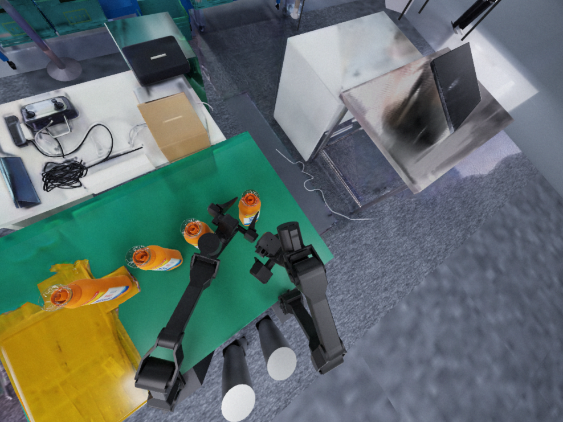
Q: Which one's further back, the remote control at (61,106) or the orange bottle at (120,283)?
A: the remote control
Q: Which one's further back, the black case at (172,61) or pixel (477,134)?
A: pixel (477,134)
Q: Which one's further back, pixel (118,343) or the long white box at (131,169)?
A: the long white box at (131,169)
